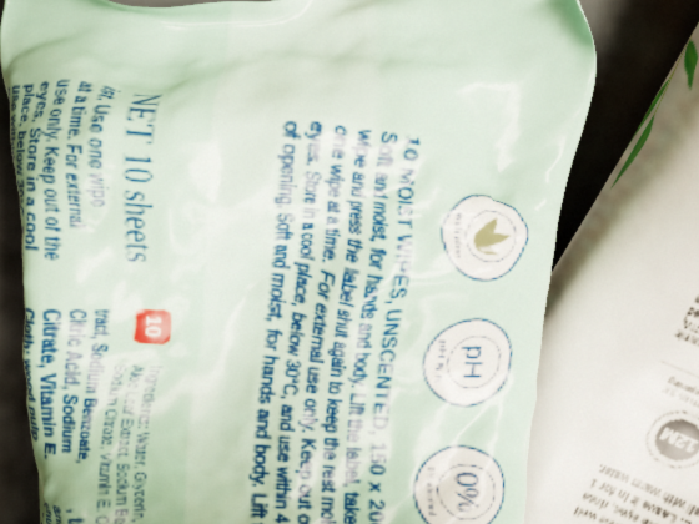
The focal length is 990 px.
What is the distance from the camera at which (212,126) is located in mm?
123

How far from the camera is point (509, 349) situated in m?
0.136

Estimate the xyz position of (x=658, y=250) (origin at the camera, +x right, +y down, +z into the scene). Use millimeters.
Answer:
(43, -2, 140)

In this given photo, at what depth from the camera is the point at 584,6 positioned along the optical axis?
16.3cm

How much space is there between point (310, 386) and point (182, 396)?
1.7 centimetres

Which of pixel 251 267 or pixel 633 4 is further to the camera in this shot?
pixel 633 4

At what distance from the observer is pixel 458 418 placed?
0.441ft

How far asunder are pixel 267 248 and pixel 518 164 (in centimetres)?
3.6

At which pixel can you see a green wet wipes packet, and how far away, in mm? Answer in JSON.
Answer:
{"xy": [372, 285], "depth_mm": 127}

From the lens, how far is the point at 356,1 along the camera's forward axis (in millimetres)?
136

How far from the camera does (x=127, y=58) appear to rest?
5.15 inches

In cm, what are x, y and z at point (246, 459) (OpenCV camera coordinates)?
(-1.4, 2.6, 13.1)

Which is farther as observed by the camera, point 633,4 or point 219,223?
point 633,4

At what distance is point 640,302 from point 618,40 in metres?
0.048

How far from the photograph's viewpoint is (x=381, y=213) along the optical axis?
0.418 ft

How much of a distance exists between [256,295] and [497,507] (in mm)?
43

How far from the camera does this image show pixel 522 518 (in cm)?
14.1
